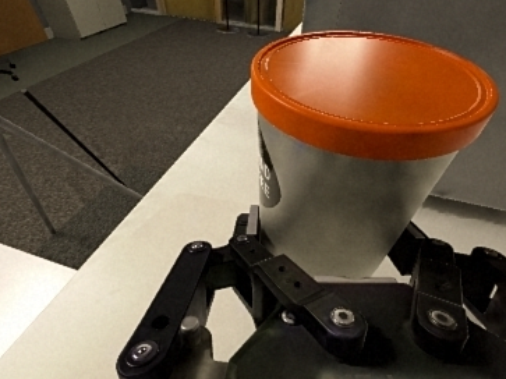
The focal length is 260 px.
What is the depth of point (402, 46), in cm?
10.1
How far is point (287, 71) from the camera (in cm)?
8.4
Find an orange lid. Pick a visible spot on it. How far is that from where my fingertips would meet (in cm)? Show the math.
Where the fingertips would meet: at (318, 216), depth ≈ 16.6 cm
Orange lid: at (307, 71), depth ≈ 8.4 cm
Forward = object depth − fingertip depth = 8.4 − 16.6 = -8.2 cm
Right of the fingertips ≈ -1.8 cm
Down from the fingertips ≈ -4.8 cm
Distance = √(forward² + right² + down²) = √((-8.2)² + (-1.8)² + (-4.8)²) = 9.7 cm
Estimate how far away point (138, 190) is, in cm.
157.8
